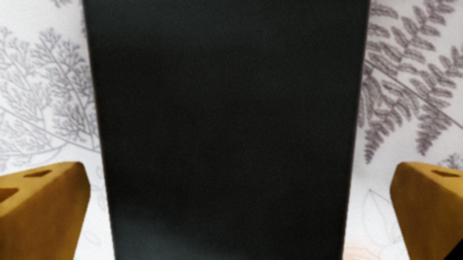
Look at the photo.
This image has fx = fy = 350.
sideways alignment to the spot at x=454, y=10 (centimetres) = 7 right
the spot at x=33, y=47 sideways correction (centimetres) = 7 left
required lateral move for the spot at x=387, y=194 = right
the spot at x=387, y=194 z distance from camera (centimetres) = 13
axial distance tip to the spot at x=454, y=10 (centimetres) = 3
